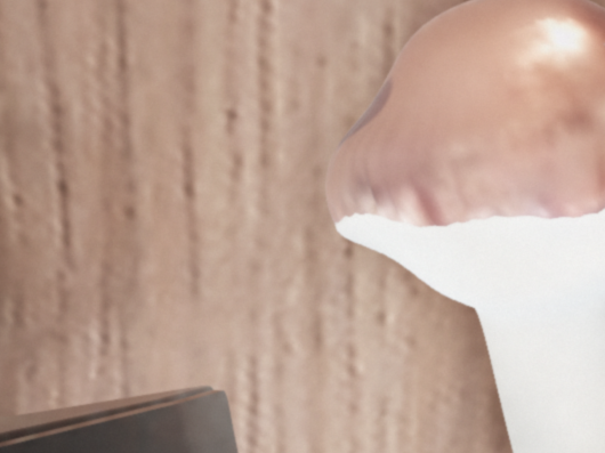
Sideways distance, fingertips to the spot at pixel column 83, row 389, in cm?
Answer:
I'd say 6.2cm left.
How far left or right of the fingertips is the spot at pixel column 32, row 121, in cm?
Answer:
Approximately 6.6cm left.
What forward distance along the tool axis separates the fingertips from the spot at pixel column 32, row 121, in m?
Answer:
Around 0.072m forward.
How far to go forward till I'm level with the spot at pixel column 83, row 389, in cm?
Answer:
5.3cm more.
